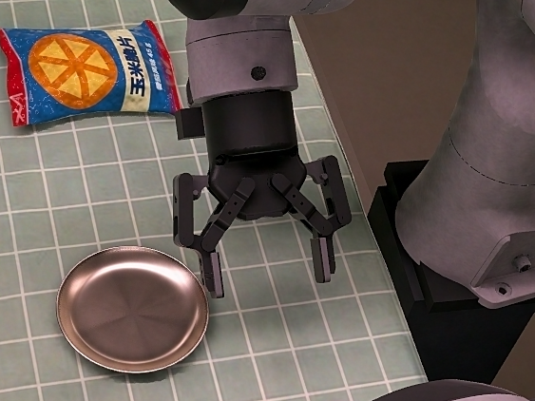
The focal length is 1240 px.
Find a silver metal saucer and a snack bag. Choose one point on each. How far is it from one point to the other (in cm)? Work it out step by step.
Silver metal saucer: at (134, 305), depth: about 114.4 cm
Snack bag: at (135, 72), depth: about 126.1 cm
Gap across the image: about 22.9 cm
Depth gap = 126.1 - 114.4 = 11.7 cm
Total distance = sqrt(gap across the image^2 + depth gap^2) = sqrt(22.9^2 + 11.7^2) = 25.7 cm
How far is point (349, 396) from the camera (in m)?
1.118
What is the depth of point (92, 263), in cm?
115.7
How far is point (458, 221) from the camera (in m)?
1.147
